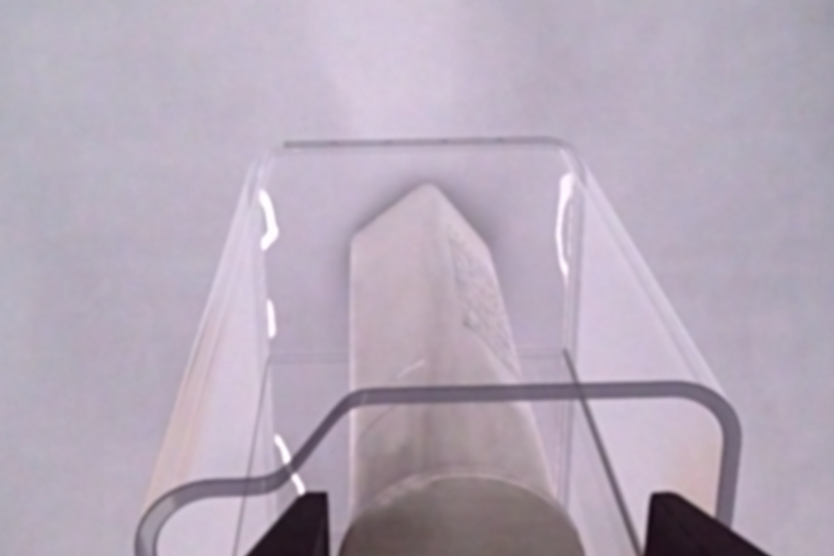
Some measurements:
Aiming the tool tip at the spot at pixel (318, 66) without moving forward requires 24 millimeters to the left and 31 millimeters up.
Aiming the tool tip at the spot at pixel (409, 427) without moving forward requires 9 millimeters to the left and 10 millimeters up.
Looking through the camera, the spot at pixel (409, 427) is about 122 millimeters away.
